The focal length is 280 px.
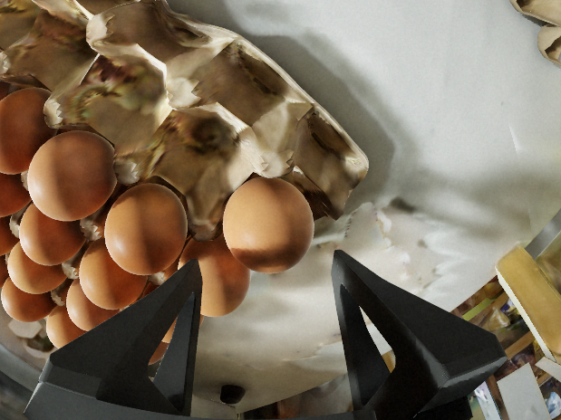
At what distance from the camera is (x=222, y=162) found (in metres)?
0.149

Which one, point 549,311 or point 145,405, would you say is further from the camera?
point 549,311

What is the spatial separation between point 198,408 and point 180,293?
11.49 inches

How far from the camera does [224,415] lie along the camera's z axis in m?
0.290

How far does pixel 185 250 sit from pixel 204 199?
0.034m

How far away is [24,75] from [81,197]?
0.080 meters

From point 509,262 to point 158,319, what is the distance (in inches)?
12.98

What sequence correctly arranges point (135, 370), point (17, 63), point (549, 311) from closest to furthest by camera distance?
point (135, 370)
point (17, 63)
point (549, 311)

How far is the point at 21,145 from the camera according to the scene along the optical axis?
3.38 inches

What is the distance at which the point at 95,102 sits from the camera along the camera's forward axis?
0.110m

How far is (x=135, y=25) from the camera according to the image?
0.089 m

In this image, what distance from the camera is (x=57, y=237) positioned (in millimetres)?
115

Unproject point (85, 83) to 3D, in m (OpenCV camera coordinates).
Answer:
(-0.093, -0.061, 0.100)

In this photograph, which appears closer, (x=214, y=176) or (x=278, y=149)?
(x=278, y=149)

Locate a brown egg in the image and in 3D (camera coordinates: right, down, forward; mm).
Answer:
(259, 226), at (-8, 7, 110)

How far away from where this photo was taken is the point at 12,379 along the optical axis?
0.662ft

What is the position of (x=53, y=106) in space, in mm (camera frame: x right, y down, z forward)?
(-101, -46, 88)

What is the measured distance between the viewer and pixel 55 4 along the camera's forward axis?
7.4 cm
